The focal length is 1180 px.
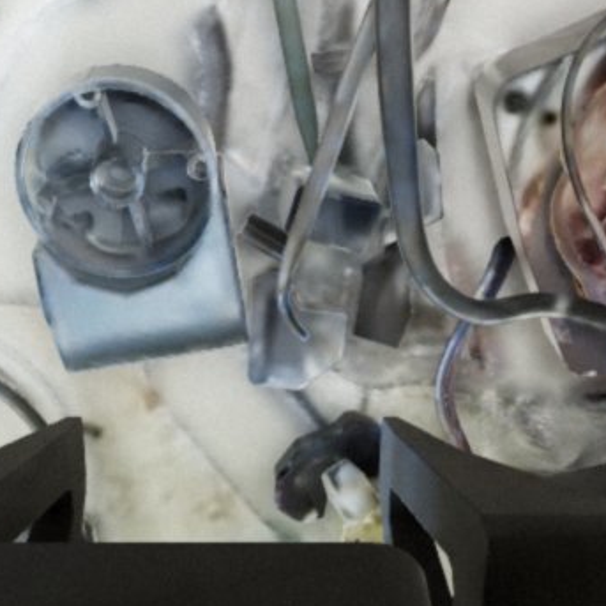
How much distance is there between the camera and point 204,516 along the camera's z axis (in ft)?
1.019

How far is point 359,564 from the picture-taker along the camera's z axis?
0.122m

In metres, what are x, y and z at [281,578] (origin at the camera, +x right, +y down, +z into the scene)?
(-0.002, 0.028, 0.121)

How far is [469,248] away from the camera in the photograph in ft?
0.939

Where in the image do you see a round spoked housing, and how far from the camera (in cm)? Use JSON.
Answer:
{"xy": [129, 200], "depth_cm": 24.7}

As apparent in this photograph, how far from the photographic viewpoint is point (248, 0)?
0.257 metres

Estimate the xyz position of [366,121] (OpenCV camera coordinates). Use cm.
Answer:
(1.5, -4.2, 27.1)

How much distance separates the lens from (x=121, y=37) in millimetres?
258

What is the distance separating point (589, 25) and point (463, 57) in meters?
0.030

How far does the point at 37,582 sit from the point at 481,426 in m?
0.200

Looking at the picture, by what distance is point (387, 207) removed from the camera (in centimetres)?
28.0

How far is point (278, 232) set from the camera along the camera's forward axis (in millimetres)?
270

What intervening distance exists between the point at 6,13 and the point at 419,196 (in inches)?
3.94

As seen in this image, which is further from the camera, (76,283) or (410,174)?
(76,283)

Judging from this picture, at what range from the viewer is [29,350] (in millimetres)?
287

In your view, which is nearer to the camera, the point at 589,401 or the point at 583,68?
the point at 583,68

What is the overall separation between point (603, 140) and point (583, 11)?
0.158 ft
